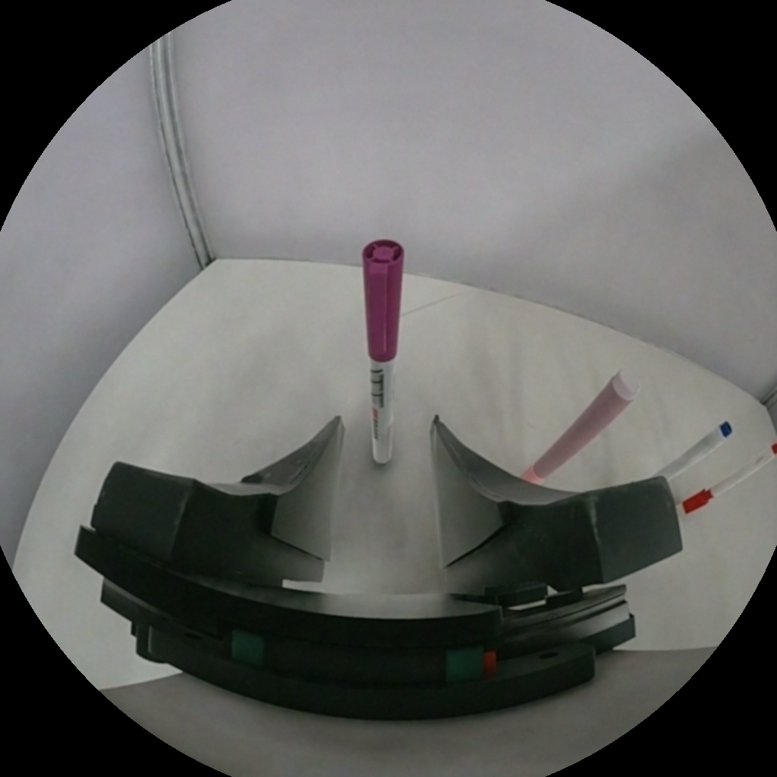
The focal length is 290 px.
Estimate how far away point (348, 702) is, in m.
0.014
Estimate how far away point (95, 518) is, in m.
0.025
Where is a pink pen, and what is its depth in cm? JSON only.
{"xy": [602, 413], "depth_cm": 8.7}
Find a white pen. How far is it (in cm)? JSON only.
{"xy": [382, 375], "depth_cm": 10.9}
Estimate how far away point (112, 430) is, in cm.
18.5
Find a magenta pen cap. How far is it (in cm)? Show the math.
Location: (381, 303)
Edge pixels: (364, 300), (401, 300)
Size in the image = 401 - 364 = 37 px
Actual size ≈ 1.1 cm
Distance = focal length × actual size / size in the image = 290 × 1.1 / 37 = 8.6 cm
